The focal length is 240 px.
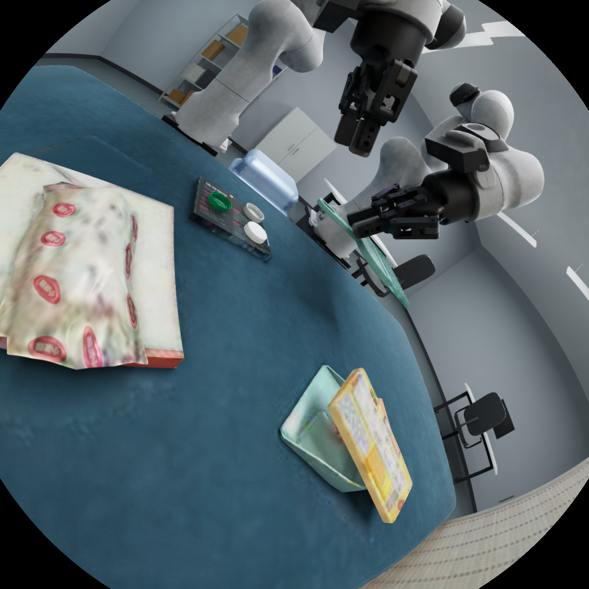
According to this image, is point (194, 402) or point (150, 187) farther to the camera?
point (150, 187)

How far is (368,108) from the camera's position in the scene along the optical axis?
0.552ft

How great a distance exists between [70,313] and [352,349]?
410 millimetres

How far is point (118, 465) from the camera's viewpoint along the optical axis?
8.8cm

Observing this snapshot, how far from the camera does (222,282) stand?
261 mm

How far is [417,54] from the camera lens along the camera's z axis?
12.7cm

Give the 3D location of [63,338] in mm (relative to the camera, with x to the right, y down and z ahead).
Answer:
(-110, 21, 75)

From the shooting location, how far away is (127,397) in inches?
4.73

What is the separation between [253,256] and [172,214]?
0.471 feet

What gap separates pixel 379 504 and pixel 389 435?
81 millimetres

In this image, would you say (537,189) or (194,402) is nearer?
(194,402)

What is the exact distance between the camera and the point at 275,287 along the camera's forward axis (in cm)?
34.3

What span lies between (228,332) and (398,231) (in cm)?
22.2

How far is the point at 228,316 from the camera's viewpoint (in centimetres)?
23.9

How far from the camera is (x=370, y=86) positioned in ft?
0.537

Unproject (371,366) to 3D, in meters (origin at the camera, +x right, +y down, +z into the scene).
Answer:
(0.151, 0.140, 0.438)

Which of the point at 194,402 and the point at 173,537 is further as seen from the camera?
the point at 194,402
